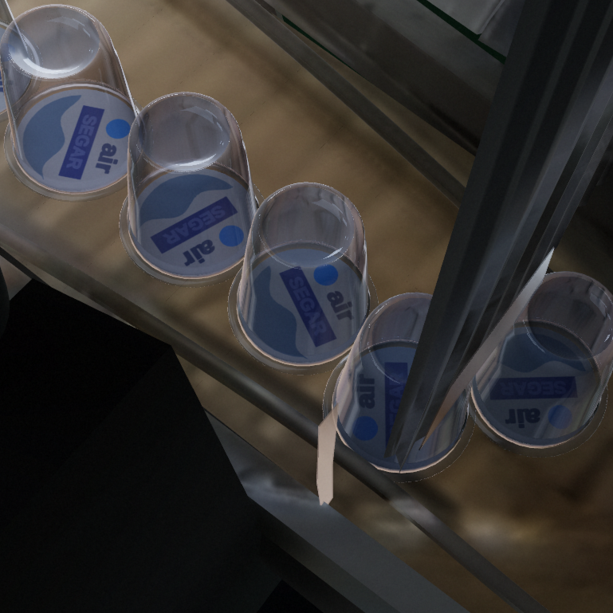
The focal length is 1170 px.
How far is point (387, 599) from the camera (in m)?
0.509
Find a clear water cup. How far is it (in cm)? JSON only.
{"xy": [97, 107], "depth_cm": 55.1}
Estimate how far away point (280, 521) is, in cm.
51.8
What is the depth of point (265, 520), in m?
0.535
